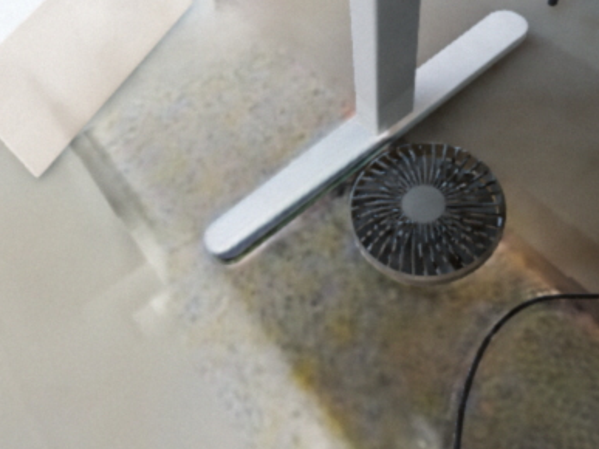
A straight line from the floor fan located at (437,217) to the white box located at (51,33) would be 67.1 cm long.
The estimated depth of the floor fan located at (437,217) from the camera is 79.1 cm.
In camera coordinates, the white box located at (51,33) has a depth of 90.0 cm.
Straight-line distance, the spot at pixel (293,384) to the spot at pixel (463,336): 23.5 cm.
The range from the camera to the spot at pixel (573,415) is 74.6 cm.
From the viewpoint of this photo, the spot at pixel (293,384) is 79.6 cm away.
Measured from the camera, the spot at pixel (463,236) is 77.3 cm away.
